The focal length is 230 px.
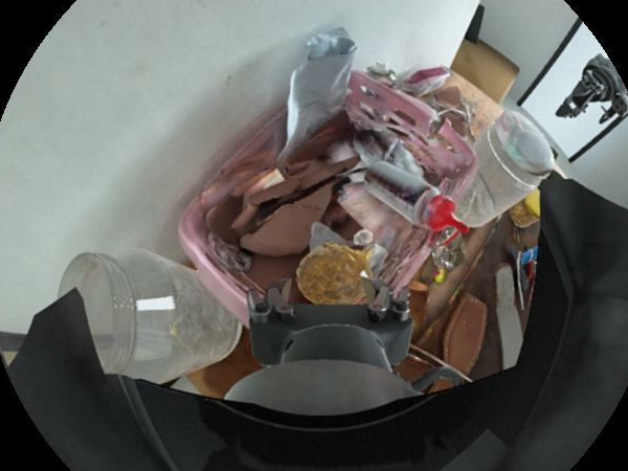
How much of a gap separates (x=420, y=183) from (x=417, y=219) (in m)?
0.040

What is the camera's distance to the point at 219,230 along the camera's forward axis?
0.284 meters

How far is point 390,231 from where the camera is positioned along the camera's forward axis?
0.314 meters

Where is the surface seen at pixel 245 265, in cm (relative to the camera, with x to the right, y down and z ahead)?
(-8.9, 3.8, 29.4)

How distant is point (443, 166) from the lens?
33.2cm

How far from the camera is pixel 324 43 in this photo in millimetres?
213

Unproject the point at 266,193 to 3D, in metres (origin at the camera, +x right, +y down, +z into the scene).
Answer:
(-0.063, -0.056, 0.303)

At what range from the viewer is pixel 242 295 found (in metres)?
0.232

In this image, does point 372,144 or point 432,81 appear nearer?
point 372,144

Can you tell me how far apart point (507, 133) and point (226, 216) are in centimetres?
38.2

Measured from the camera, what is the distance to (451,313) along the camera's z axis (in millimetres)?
308

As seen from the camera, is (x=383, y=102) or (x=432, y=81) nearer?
(x=383, y=102)

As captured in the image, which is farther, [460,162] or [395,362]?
[460,162]

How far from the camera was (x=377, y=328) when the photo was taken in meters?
0.112

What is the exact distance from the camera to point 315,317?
0.415 feet

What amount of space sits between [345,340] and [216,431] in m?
0.076

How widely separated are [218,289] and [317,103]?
269 mm
